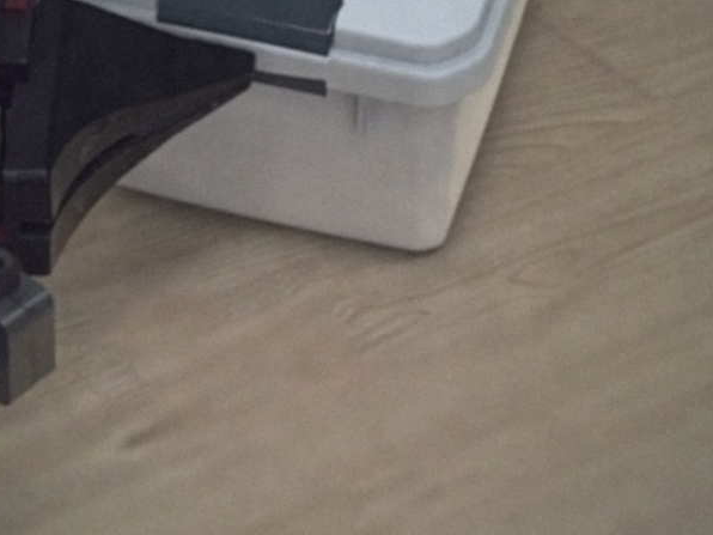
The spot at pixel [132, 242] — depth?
About 117.4 centimetres.
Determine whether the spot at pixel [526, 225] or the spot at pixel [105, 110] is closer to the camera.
The spot at pixel [105, 110].
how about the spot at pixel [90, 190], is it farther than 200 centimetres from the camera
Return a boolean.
False
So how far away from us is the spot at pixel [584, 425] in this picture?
About 111.9 centimetres.
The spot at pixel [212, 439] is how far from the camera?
About 111.5 centimetres.
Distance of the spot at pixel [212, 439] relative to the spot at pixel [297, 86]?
About 14.5 centimetres.
